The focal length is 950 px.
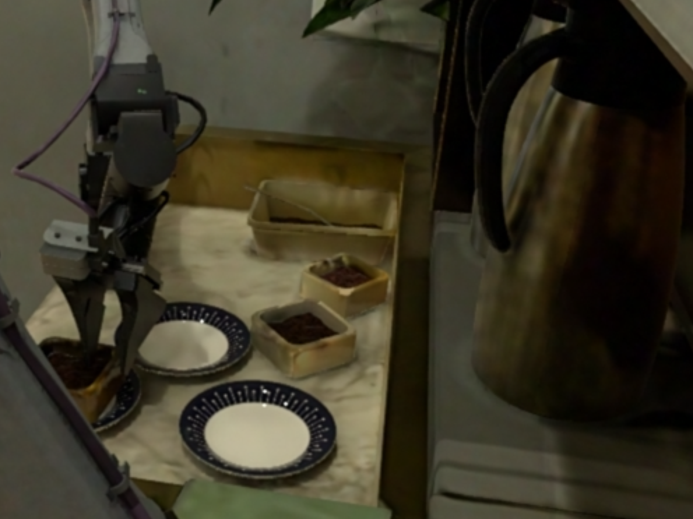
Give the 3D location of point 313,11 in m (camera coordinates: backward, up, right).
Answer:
(-1.320, 0.342, -0.047)

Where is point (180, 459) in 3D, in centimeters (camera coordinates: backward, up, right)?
(-88.3, -18.8, -15.5)

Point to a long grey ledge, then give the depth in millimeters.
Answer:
(477, 441), 670 millimeters

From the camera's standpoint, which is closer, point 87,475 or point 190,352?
point 87,475

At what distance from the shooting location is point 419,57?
4.414 ft

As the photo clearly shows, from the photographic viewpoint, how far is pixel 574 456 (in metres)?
0.666

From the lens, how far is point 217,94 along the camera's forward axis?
1390mm

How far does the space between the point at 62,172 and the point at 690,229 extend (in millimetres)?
952

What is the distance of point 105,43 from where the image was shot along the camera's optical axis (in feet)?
3.000

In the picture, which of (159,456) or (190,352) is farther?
(190,352)

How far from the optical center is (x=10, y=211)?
1503mm

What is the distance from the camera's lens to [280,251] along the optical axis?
4.140 ft

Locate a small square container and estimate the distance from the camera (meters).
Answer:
[299,348], 1.005 meters

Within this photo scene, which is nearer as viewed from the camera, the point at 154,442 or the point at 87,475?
the point at 87,475

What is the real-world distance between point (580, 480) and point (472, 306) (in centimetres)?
22.8

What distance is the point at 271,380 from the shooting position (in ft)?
3.331

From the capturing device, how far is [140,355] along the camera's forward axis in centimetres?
101.8

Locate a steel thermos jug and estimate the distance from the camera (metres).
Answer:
[590, 218], 0.636 metres

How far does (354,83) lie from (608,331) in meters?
0.781

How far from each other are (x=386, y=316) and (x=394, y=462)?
43.8 centimetres
